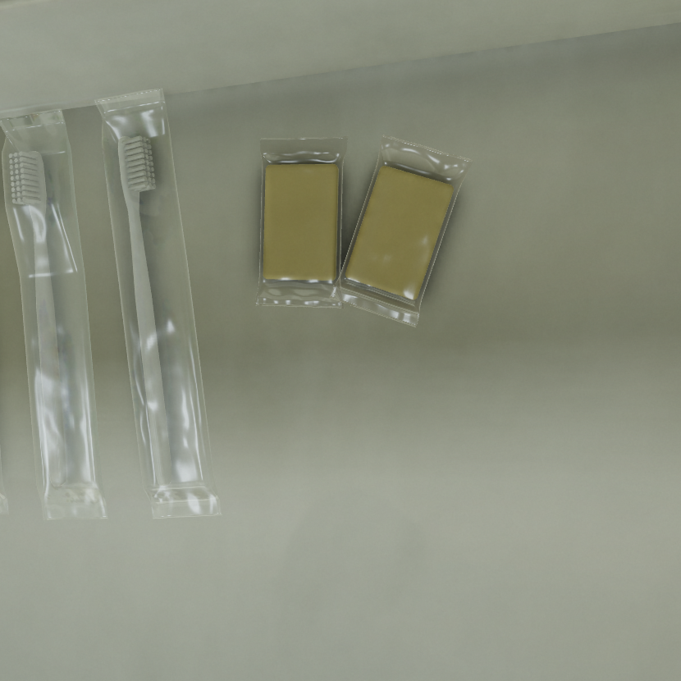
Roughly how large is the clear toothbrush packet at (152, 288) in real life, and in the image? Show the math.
Actual size ≈ 20.7 cm
Edges: (126, 93), (184, 517)
Size in the image = √((184 - 126)² + (517 - 93)²) = 428 px
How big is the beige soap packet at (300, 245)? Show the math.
Actual size ≈ 7.9 cm
Edges: (299, 306), (303, 137)
Size in the image = √((303 - 299)² + (306 - 137)²) = 169 px
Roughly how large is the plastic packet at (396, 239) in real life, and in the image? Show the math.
Actual size ≈ 7.8 cm
Edges: (372, 313), (428, 147)
Size in the image = √((428 - 372)² + (313 - 147)²) = 175 px
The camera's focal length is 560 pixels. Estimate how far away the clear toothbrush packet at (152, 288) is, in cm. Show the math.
Distance from the camera = focal length · actual size / size in the image = 560 · 20.7 / 428 = 27.1 cm
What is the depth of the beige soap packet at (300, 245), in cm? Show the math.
Distance from the camera = focal length · actual size / size in the image = 560 · 7.9 / 169 = 26.2 cm
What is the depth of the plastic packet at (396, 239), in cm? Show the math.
Distance from the camera = focal length · actual size / size in the image = 560 · 7.8 / 175 = 25.0 cm
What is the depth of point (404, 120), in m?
0.254
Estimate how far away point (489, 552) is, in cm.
24.4
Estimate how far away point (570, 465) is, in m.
0.239
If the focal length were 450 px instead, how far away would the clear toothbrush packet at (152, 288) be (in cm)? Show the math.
Distance from the camera = focal length · actual size / size in the image = 450 · 20.7 / 428 = 21.8 cm
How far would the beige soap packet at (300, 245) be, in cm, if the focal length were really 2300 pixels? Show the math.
Distance from the camera = focal length · actual size / size in the image = 2300 · 7.9 / 169 = 107.5 cm
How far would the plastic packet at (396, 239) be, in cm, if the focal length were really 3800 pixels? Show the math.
Distance from the camera = focal length · actual size / size in the image = 3800 · 7.8 / 175 = 169.4 cm
